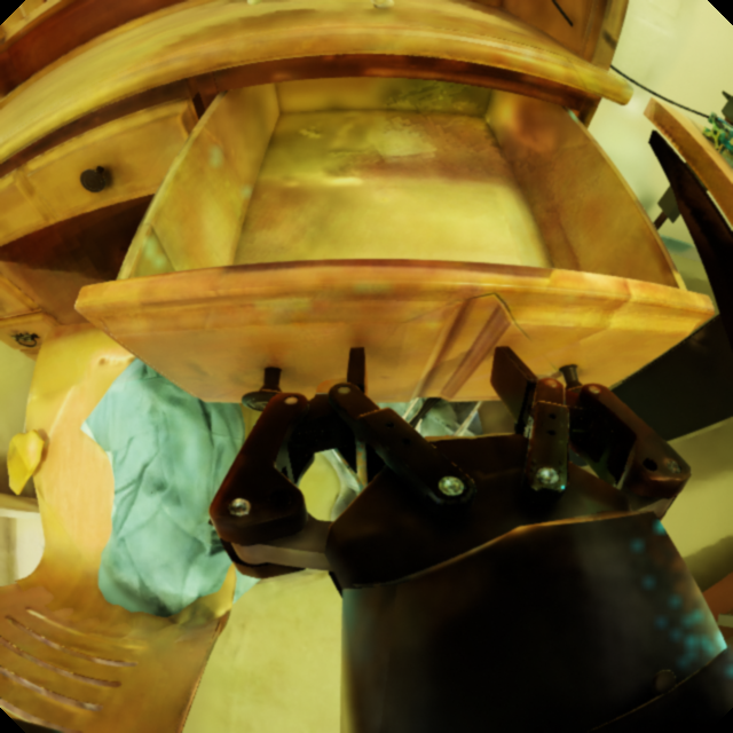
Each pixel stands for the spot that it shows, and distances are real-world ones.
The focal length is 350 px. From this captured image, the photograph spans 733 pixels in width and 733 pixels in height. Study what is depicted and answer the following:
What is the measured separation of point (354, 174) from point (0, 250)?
0.653 m

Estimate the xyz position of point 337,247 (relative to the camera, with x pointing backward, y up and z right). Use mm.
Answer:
(-293, 105, -26)

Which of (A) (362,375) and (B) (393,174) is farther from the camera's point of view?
(B) (393,174)

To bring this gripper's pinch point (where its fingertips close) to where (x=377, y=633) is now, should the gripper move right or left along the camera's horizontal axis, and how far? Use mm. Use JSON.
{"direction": "left", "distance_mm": 30}

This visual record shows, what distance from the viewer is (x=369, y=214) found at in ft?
1.015

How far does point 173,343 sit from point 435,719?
0.559 feet

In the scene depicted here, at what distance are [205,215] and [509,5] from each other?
1.593ft

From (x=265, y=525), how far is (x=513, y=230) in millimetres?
339

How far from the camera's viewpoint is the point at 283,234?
0.300 m

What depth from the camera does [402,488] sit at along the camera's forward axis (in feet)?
0.270

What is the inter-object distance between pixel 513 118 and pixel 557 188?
14.3cm

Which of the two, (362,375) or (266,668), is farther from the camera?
(266,668)

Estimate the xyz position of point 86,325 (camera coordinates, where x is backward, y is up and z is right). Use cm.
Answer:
(-48.5, 7.5, -51.5)

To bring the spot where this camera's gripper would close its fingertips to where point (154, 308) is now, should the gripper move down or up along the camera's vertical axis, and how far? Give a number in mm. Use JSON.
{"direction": "up", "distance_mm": 22}

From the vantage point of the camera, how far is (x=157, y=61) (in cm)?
16.1

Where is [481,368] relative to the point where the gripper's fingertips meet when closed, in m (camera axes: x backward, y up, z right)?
(-0.018, -0.005, 0.034)

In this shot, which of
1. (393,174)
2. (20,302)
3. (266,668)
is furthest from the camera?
(266,668)

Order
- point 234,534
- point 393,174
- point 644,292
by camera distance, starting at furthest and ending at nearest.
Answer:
point 393,174, point 644,292, point 234,534

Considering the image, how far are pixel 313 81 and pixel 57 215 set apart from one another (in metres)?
0.385

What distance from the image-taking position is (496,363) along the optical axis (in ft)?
0.526

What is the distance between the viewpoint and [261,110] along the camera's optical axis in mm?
318

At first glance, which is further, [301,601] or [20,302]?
[301,601]

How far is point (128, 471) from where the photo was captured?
1.189ft

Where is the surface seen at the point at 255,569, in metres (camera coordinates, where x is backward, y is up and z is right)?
(-0.077, -0.054, -0.029)

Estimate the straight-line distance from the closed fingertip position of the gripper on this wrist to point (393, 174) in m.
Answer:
0.262

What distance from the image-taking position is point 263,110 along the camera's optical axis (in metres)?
0.327

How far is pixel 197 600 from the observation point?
1.043ft
